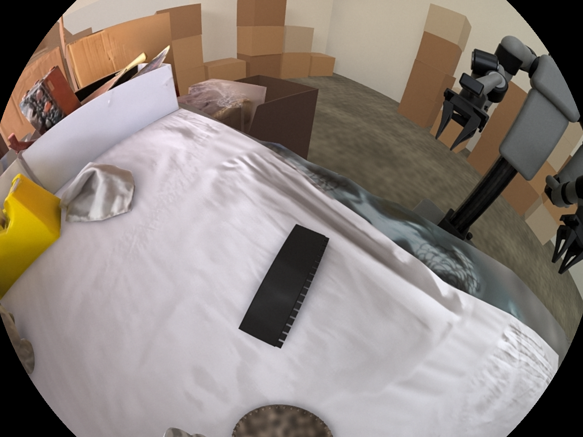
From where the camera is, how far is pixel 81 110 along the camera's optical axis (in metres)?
0.173

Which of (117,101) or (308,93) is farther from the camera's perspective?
(308,93)

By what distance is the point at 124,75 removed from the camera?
28.6 cm

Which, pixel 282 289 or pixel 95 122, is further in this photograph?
pixel 95 122

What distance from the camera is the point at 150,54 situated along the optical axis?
387 mm

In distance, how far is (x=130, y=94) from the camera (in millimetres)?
234

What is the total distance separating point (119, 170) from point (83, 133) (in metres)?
0.134

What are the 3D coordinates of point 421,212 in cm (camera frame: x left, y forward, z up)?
(-68.3, 97.1, 3.2)

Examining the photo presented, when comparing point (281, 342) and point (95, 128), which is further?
point (95, 128)

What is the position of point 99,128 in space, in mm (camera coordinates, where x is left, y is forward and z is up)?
(310, 218, 145)

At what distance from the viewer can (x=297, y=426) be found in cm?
8.9

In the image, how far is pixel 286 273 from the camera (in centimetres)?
15.5

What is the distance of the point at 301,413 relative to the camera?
0.097 metres

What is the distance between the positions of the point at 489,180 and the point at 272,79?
946mm

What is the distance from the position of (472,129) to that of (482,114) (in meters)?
0.041

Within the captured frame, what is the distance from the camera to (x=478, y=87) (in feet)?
0.622

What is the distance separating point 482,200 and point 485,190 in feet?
0.155
